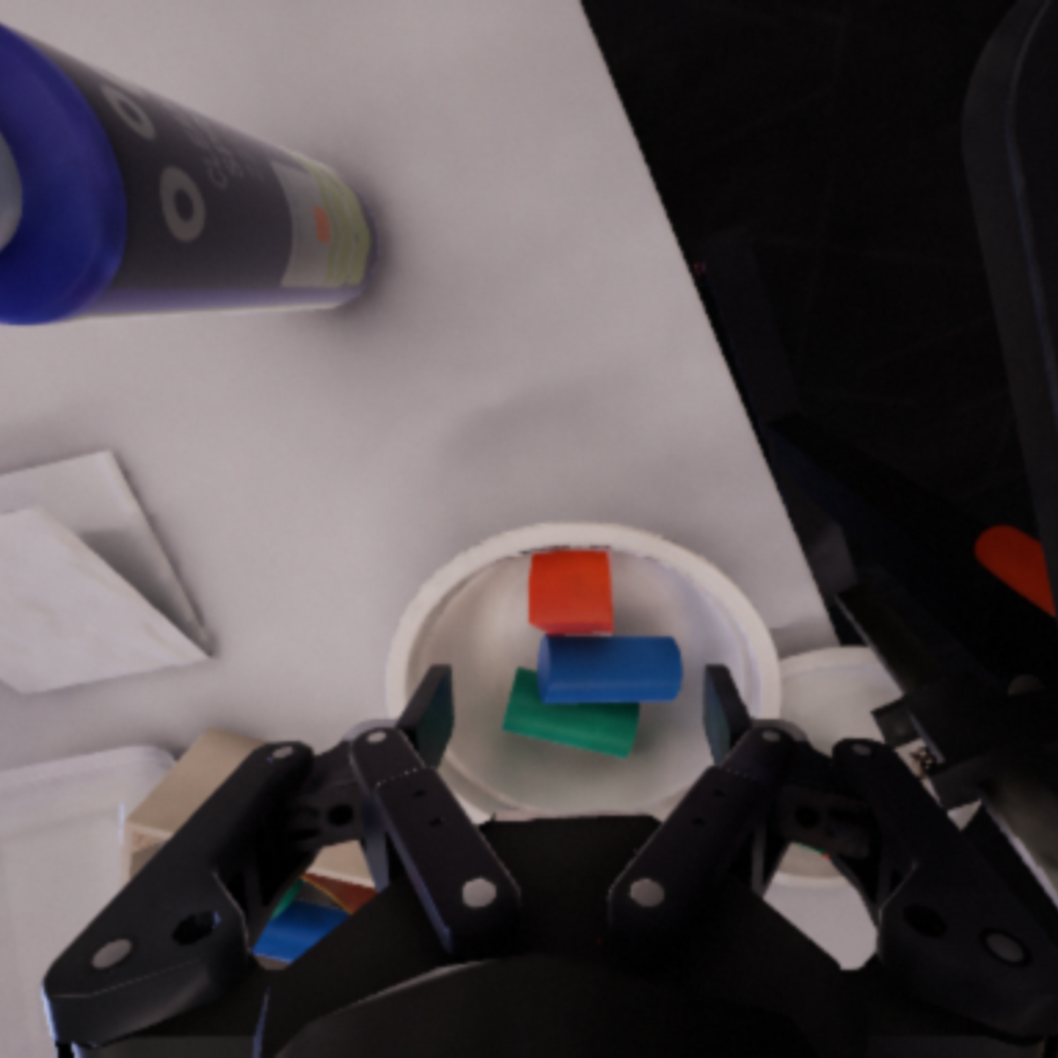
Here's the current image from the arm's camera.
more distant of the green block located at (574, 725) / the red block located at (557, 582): green block
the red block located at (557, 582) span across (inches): 1.1
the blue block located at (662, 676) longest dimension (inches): 2.5
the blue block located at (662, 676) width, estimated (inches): 1.1
